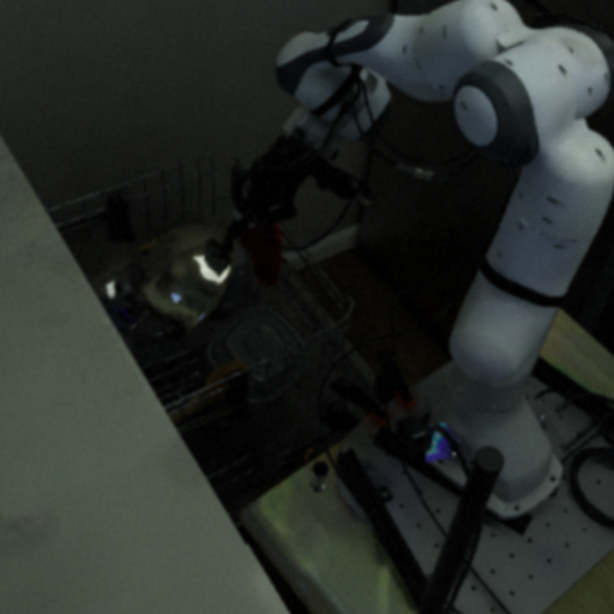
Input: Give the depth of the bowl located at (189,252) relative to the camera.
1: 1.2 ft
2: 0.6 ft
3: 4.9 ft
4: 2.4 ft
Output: 3
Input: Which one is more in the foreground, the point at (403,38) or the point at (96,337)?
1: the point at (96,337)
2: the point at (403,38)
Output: 2
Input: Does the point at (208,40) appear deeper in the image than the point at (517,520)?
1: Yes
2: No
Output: 1
